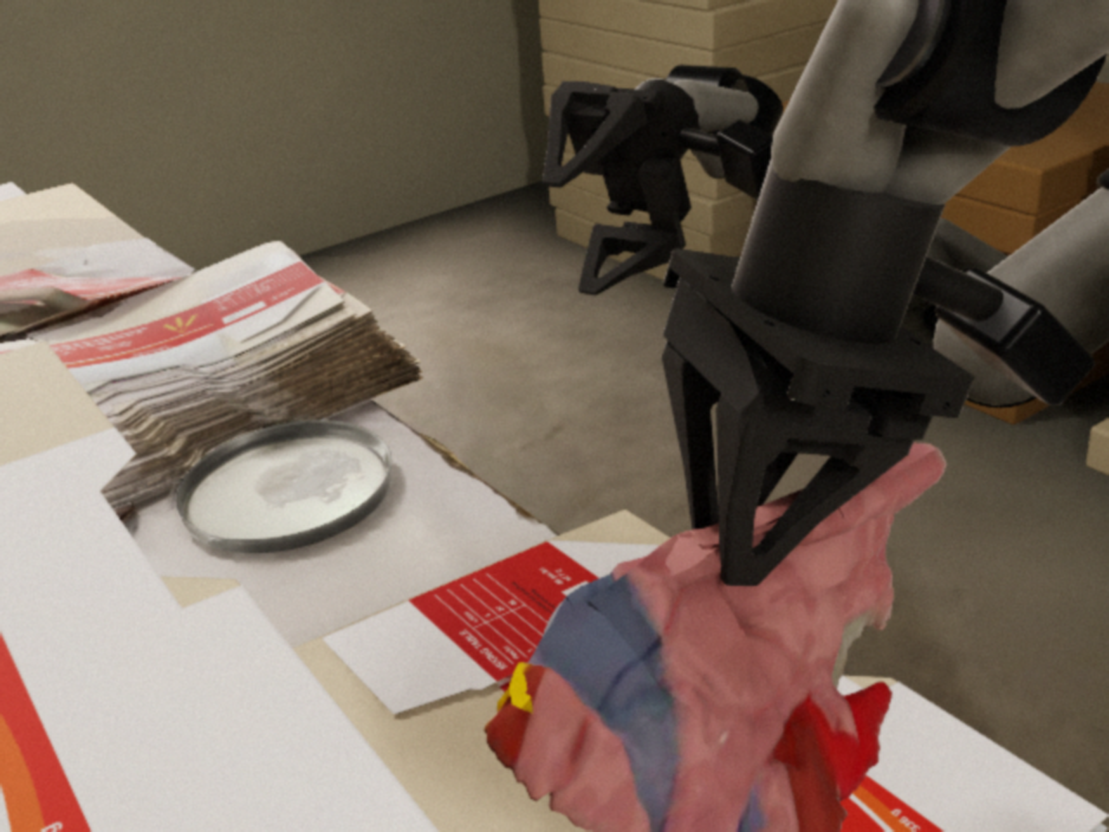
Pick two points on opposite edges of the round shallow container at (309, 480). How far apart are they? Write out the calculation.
Physical span ≈ 14.8 cm
Edge pixels: (178, 513), (391, 460)
Apparent span = √((391 - 178)² + (513 - 460)²) = 219 px
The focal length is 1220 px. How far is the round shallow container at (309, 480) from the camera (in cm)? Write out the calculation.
Depth = focal length · physical span / apparent span = 1220 · 14.8 / 219 = 82.4 cm
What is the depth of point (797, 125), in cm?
36.4
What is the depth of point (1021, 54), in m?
0.32
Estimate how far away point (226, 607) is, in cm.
32.2
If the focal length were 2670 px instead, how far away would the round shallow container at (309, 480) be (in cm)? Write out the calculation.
Depth = focal length · physical span / apparent span = 2670 · 14.8 / 219 = 180.4 cm
